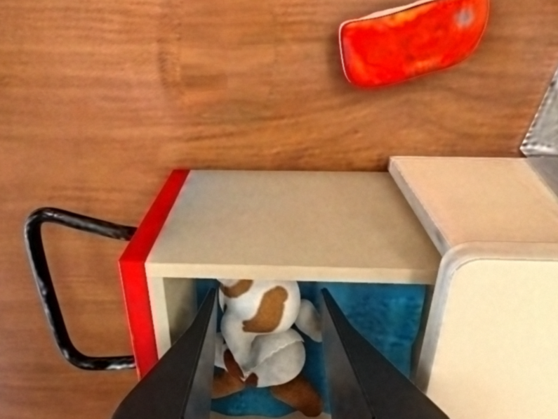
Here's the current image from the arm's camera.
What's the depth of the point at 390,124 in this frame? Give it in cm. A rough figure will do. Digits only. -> 20
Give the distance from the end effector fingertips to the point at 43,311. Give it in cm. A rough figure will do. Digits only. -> 17
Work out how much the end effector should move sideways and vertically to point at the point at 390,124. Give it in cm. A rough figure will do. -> 6 right, 7 up
